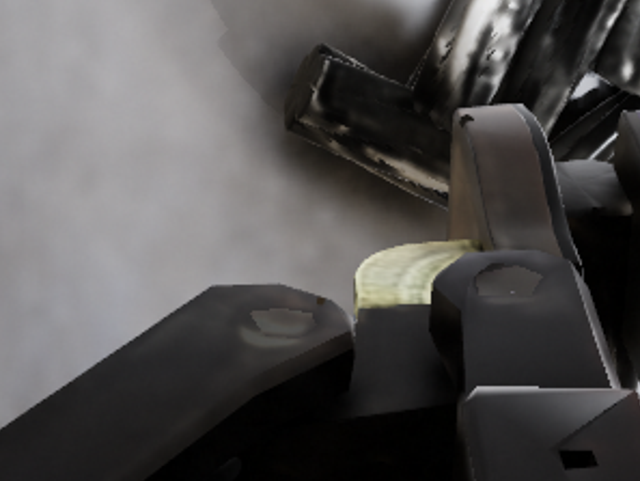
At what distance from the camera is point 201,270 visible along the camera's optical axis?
0.843 ft

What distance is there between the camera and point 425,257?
0.467 feet

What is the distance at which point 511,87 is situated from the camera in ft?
0.946

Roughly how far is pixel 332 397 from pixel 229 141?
16.6 cm

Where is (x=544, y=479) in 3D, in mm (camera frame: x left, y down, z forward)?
(-13, 14, 95)

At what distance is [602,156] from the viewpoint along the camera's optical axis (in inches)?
11.52

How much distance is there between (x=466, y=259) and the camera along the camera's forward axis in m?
0.129

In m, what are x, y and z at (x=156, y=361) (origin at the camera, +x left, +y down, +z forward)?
(0.012, 0.009, 0.115)

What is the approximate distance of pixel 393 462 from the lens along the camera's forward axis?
12.2 cm

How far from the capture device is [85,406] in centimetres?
10.9

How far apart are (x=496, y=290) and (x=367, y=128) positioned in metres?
0.162

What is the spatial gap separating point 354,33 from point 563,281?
17.6 cm

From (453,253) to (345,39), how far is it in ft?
0.519

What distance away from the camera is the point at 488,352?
11.6 cm

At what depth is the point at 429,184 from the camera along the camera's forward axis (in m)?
0.292

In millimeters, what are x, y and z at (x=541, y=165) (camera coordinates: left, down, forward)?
(-21, -7, 149)
